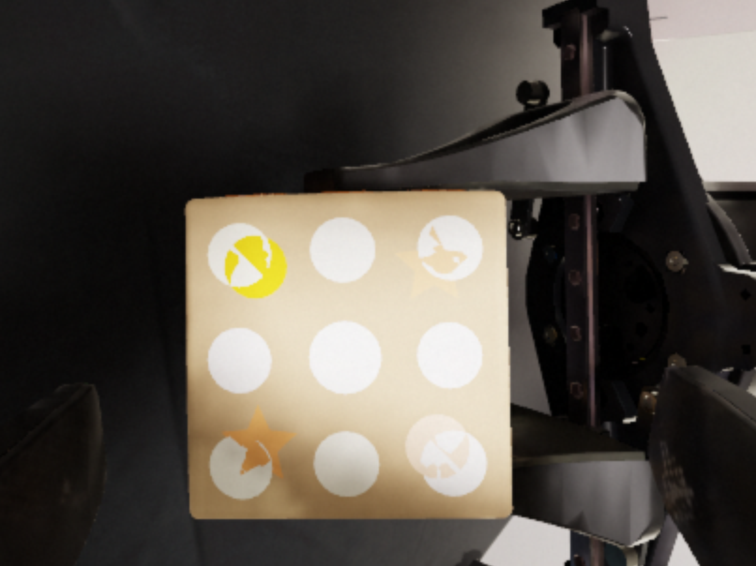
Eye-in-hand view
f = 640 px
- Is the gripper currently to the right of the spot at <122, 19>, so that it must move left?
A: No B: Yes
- B: Yes
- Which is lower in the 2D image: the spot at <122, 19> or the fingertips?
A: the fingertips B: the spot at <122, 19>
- A: the fingertips
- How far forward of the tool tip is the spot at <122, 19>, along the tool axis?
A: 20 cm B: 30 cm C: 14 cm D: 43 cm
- A: 20 cm
